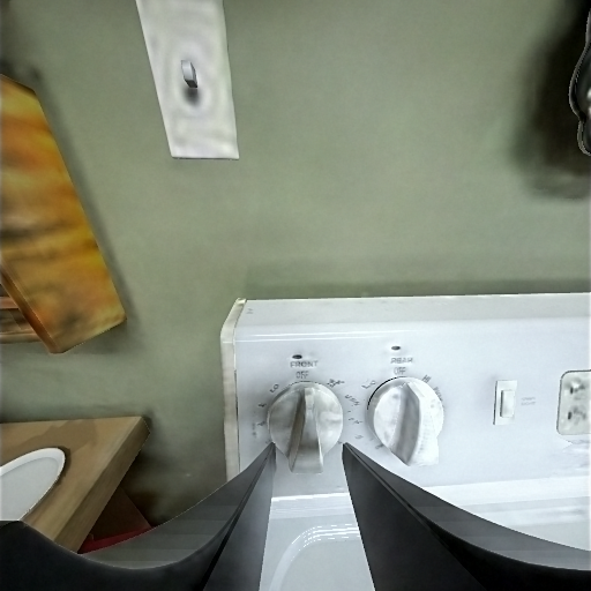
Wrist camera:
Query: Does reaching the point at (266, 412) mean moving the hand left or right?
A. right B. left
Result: B
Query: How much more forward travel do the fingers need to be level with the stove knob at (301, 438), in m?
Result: 0.007 m.
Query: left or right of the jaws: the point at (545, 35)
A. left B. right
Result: B
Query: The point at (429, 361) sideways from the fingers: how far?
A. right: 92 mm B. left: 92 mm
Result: A
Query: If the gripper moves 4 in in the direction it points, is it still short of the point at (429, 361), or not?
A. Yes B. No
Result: B
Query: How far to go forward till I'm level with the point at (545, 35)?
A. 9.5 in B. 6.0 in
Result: B
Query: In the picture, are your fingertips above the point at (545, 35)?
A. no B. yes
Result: A
